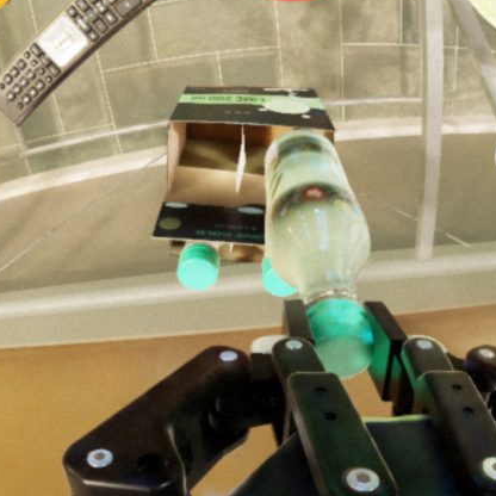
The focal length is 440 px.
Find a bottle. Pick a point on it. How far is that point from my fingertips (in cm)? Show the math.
Where the fingertips would meet: at (331, 322), depth ≈ 16.6 cm
Bottle: at (308, 250), depth ≈ 17.8 cm
Ahead = object depth − fingertip depth = 17.8 − 16.6 = 1.2 cm
Right of the fingertips ≈ -0.7 cm
Down from the fingertips ≈ -2.8 cm
Total distance = √(ahead² + right² + down²) = √(1.2² + (-0.7)² + (-2.8)²) = 3.1 cm
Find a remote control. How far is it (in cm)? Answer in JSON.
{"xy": [111, 14], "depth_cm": 28.2}
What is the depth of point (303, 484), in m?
0.073
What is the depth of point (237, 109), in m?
0.291
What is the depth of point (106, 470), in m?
0.072
